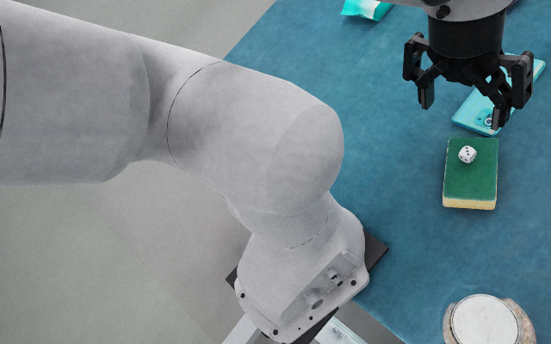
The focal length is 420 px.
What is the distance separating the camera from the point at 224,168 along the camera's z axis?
1.034 feet

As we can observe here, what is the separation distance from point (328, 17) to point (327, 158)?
0.70m

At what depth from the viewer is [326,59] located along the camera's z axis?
2.812 ft

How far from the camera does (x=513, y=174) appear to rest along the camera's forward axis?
1.974 ft

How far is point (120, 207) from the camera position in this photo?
190.7 centimetres

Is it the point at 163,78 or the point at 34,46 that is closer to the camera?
the point at 34,46

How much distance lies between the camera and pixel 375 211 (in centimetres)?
65.2

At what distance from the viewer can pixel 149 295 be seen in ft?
5.29

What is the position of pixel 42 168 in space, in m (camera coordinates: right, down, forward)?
(-0.132, -0.002, 0.238)

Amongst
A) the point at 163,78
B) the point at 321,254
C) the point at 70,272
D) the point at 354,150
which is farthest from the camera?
the point at 70,272

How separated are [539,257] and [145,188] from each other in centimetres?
165.8

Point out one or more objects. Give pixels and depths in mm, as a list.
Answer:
- green sponge (482, 192): 577 mm

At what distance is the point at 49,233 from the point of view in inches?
78.84

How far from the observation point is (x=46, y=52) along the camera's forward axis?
0.726 feet

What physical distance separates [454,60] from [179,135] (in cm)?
32.8

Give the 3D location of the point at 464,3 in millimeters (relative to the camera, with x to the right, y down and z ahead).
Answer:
(176, -157, 390)

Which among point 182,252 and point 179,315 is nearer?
point 179,315

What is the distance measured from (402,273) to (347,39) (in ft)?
1.63
